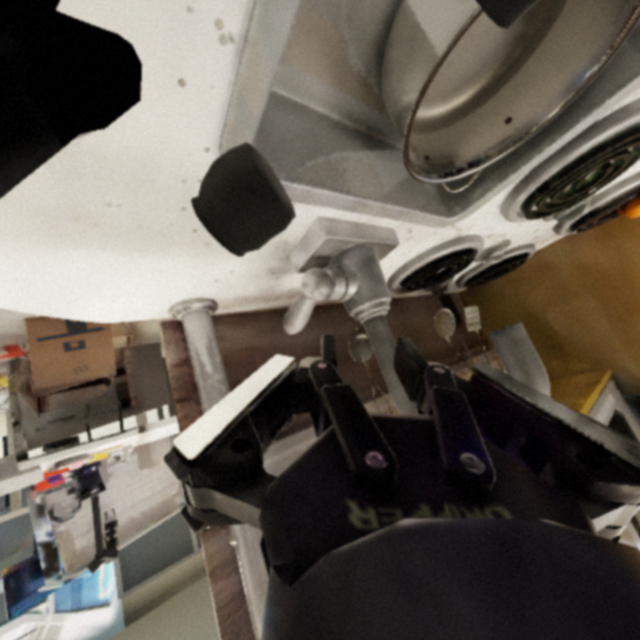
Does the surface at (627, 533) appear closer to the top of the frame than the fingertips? no
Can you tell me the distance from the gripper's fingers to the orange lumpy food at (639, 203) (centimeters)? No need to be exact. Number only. 44
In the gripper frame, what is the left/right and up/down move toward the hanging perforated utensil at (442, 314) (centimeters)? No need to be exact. 16 right; 7 down
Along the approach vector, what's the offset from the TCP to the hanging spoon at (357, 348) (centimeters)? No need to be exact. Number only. 13
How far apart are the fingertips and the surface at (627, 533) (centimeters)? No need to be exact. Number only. 34
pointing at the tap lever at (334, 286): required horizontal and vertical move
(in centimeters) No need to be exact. 2 left; 3 up
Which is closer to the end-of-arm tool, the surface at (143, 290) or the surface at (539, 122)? surface at (143, 290)
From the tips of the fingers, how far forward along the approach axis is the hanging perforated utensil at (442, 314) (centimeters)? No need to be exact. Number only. 25
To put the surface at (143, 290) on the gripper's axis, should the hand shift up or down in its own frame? up
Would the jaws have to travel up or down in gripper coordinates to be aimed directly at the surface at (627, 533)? down
